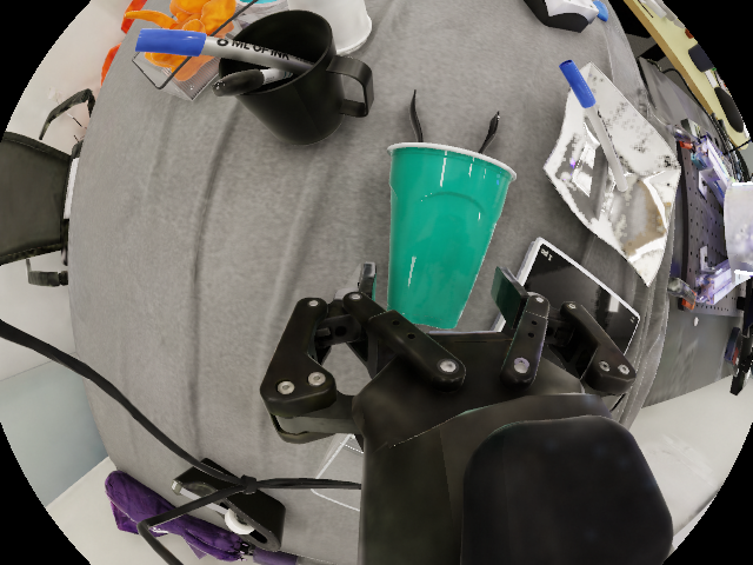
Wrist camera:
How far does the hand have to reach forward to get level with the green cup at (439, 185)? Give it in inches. 0.2
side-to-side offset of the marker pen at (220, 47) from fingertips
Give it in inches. 5.5 to the left
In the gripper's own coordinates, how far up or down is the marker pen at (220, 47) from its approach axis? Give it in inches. 6.3 up
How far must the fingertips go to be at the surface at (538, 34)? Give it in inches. 13.8
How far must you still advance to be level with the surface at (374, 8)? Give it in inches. 7.1
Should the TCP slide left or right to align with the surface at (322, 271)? left
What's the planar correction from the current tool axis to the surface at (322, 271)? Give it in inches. 3.5 to the left; 1.2 down
